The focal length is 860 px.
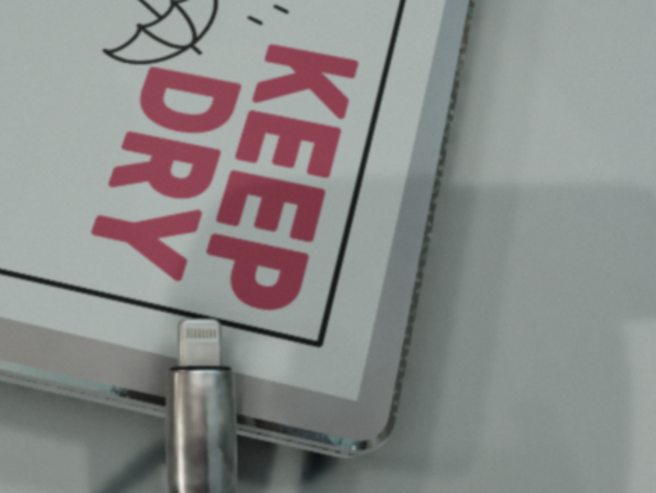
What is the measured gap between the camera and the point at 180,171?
0.480 ft

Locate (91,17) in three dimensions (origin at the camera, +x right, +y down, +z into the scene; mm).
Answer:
(-43, -42, 159)

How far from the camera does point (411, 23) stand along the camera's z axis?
161mm

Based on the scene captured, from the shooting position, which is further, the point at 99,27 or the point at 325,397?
the point at 99,27

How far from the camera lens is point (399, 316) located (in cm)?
13.7

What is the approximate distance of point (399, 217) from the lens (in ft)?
0.474

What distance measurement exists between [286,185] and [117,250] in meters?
0.030

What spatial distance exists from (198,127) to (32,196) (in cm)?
3.0

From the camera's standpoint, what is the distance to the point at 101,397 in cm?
13.6

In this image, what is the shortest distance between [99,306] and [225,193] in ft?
0.092

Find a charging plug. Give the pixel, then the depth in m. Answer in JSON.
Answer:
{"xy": [203, 440], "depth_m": 0.121}

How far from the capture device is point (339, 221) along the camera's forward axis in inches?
5.64

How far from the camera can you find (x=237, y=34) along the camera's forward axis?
0.159 m

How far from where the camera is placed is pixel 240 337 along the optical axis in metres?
0.134

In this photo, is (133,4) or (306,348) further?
(133,4)

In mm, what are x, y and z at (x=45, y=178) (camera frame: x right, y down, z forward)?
(-48, -12, 145)

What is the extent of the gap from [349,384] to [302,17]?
2.73 inches
